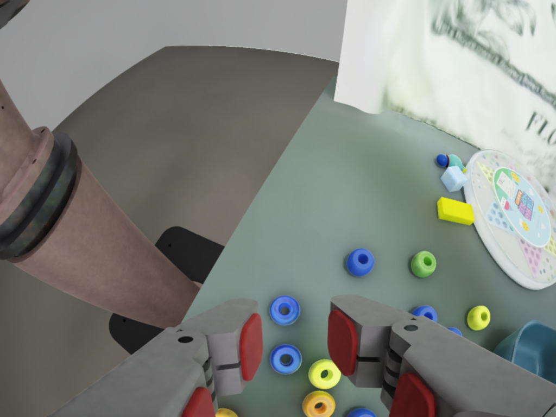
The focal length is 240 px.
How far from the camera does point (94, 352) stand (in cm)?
75.0

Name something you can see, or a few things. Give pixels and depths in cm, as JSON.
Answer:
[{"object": "yellow block", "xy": [459, 213], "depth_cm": 26.6}, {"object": "green bead", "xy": [422, 261], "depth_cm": 22.5}, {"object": "yellow bead", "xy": [480, 320], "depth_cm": 18.1}, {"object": "blue bead", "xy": [290, 301], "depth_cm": 20.9}]

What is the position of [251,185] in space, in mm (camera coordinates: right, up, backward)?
(-137, 120, -1254)

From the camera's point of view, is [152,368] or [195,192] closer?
[152,368]

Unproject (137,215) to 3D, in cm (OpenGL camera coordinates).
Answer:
(-75.7, -3.9, -115.5)

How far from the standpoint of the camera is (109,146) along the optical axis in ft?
4.897

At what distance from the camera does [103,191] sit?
0.835ft

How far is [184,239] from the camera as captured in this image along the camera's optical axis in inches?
32.12

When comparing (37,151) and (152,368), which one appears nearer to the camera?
(152,368)

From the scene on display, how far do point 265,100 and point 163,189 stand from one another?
101.1 centimetres

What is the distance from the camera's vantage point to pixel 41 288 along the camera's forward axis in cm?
88.2

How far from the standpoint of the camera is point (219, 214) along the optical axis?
115.8 cm

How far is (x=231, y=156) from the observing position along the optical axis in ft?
4.519

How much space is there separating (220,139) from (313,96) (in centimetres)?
82.1

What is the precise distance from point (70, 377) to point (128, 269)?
1.135 meters

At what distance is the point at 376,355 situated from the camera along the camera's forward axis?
0.086 meters

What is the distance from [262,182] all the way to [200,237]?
541 mm

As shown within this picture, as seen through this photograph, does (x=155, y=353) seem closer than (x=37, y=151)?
Yes
